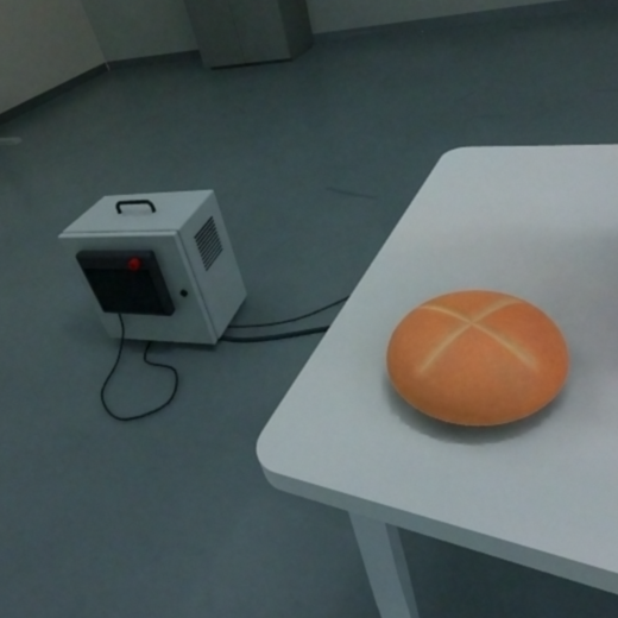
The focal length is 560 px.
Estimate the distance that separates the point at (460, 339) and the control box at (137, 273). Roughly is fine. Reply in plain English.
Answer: The distance is about 4 feet.
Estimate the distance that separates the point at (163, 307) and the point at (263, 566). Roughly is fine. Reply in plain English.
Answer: The distance is about 3 feet.
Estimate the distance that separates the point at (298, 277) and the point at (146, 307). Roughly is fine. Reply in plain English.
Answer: The distance is about 2 feet.
